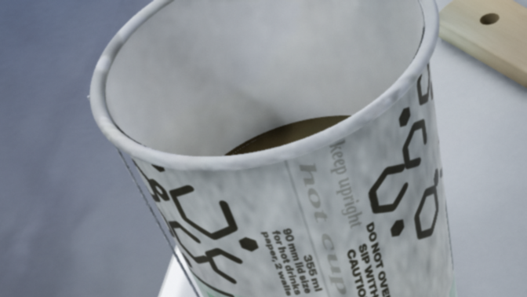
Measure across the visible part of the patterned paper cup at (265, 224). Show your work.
Real span ≈ 7.4 cm
Edge pixels: (161, 232), (447, 211)
Span in pixels = √((447 - 161)² + (232 - 211)²) = 287 px
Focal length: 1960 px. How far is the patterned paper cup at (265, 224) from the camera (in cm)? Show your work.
Distance from the camera = focal length × real span / span in pixels = 1960 × 7.4 / 287 = 50.5 cm
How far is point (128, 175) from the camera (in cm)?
215.2
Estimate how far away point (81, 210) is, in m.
2.126
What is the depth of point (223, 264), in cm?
49.2
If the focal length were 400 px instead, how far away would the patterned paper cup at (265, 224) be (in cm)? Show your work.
Distance from the camera = focal length × real span / span in pixels = 400 × 7.4 / 287 = 10.3 cm
